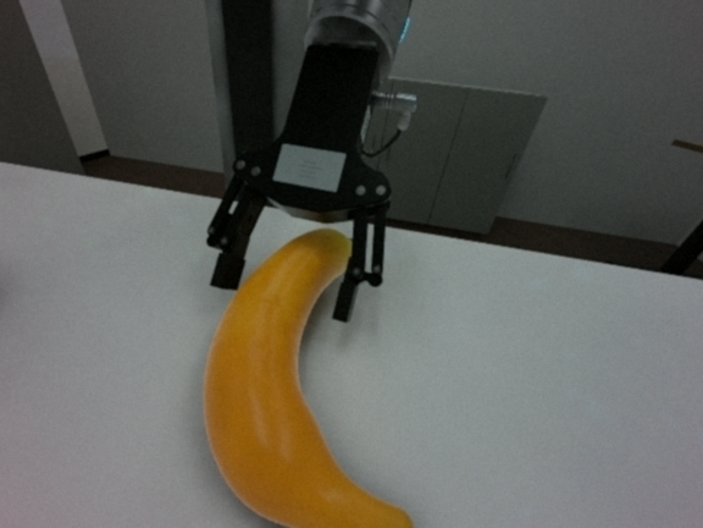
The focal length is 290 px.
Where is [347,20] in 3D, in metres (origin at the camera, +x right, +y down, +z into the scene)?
(-0.003, -0.127, 0.152)

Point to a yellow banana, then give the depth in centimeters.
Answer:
(241, 385), 9.9 centimeters

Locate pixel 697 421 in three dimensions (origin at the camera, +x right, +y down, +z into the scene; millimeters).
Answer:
(175, 80, 162)

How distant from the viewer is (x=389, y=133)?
1753 millimetres

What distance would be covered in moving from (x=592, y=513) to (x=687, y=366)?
0.462 feet

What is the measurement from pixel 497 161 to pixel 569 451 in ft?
6.302

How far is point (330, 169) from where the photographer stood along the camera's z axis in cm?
15.5

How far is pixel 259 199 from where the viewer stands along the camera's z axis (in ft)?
0.556

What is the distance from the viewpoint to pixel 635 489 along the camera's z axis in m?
0.129

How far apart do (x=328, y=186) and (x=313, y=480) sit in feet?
0.411

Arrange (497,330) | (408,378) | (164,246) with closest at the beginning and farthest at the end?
(408,378), (497,330), (164,246)

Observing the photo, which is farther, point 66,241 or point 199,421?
point 66,241

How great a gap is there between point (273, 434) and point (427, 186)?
1.950 meters

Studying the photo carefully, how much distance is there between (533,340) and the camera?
19.5 centimetres

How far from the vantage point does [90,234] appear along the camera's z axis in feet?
0.733

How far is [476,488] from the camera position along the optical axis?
0.119 meters

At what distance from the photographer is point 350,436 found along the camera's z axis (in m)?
0.127

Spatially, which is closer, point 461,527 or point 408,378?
point 461,527
